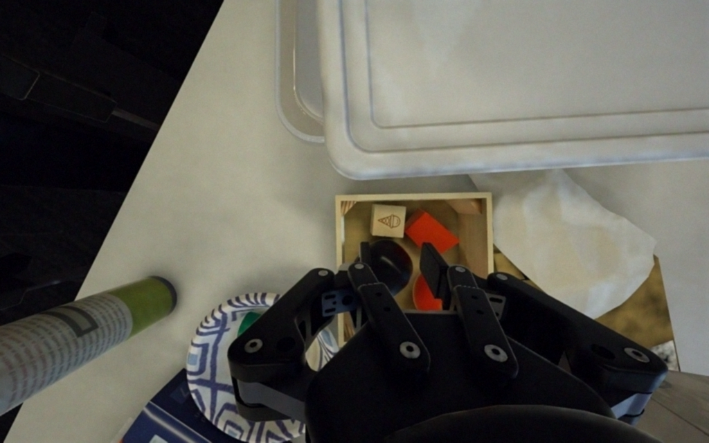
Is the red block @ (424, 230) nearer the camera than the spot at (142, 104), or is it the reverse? I'd say the red block @ (424, 230).
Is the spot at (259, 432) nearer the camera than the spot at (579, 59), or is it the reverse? I'd say the spot at (579, 59).
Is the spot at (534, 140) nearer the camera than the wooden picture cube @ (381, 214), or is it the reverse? I'd say the spot at (534, 140).
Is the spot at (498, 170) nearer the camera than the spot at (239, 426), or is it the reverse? I'd say the spot at (498, 170).
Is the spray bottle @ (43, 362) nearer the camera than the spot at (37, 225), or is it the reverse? I'd say the spray bottle @ (43, 362).
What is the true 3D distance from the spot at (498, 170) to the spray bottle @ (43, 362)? Roughly 29.7 centimetres.
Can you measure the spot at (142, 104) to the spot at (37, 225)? Around 81.7 centimetres.
